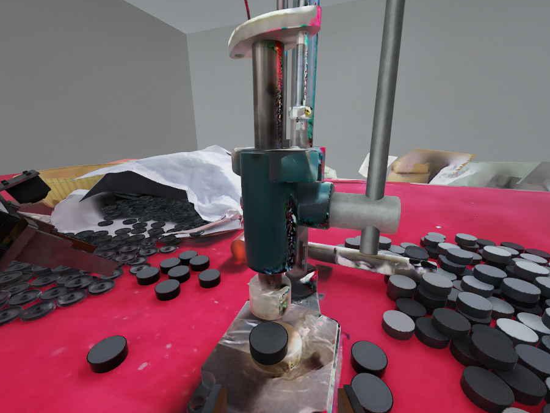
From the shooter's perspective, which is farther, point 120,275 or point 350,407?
point 120,275

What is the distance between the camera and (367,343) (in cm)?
24.5

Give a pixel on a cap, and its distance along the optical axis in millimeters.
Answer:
(529, 394), 196 millimeters

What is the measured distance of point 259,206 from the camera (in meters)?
0.163

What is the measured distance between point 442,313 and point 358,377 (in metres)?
0.136

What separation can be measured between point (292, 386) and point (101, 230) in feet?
1.955

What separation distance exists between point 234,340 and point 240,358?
0.022 m

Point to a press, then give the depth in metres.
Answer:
(300,412), 0.168 metres

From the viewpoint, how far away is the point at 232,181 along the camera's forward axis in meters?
0.609

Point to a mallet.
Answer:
(320, 251)

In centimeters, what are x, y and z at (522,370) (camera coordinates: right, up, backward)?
(23.3, -15.5, -21.6)

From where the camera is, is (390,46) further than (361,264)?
No

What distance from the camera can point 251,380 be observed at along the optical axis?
0.624 feet

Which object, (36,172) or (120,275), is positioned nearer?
(36,172)

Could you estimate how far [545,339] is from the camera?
9.85 inches

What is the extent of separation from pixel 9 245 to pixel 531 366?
460mm

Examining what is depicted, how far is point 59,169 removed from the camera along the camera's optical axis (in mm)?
893

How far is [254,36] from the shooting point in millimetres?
140

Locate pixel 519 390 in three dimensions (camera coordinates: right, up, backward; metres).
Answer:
(0.212, -0.161, -0.199)

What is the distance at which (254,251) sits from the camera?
17.5cm
